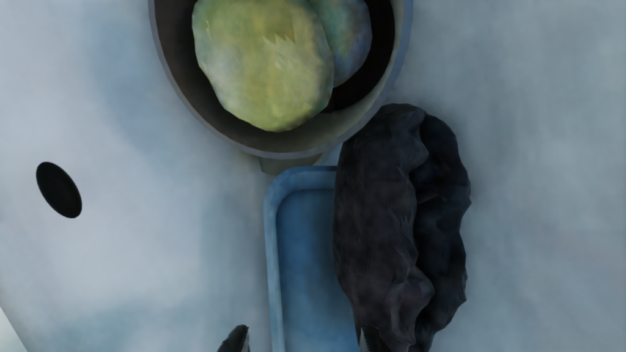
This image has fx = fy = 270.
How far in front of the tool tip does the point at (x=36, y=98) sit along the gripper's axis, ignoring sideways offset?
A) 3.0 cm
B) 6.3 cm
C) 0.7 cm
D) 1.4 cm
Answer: B
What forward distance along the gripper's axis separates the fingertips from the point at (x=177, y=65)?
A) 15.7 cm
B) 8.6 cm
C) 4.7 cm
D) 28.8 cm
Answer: C
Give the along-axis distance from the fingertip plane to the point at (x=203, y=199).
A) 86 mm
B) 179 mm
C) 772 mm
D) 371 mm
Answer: A
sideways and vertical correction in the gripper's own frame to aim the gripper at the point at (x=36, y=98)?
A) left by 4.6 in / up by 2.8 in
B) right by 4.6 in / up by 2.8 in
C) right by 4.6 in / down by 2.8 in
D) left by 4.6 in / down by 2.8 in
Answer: A
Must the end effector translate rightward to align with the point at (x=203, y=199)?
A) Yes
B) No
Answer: B
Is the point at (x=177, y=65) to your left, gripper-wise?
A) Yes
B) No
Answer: A
